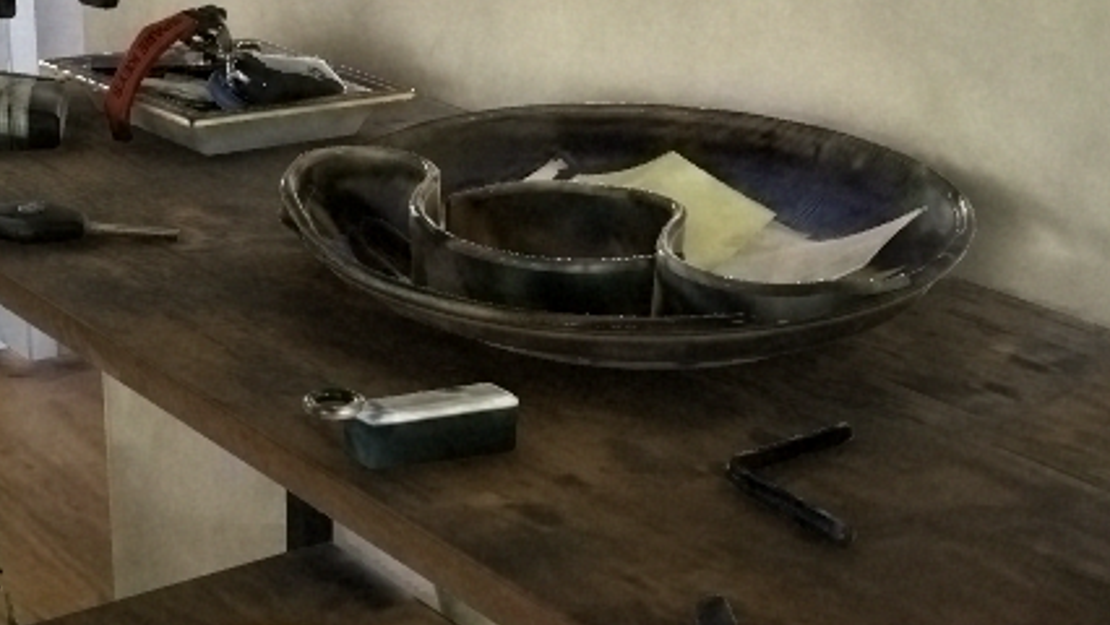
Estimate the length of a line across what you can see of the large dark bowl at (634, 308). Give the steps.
Physical size ~ 27.2 cm
Edges: (281, 221), (966, 250)
Size in pixels = sqrt((966 - 281)**2 + (250 - 221)**2) = 686 px
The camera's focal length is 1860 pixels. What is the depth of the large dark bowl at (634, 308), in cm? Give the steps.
Depth = focal length * physical size / size in pixels = 1860 * 27.2 / 686 = 73.7 cm
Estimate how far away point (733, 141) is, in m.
0.873
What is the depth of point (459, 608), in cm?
124.6
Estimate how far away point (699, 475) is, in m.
0.624
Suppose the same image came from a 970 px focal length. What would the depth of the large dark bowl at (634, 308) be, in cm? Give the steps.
Depth = focal length * physical size / size in pixels = 970 * 27.2 / 686 = 38.5 cm
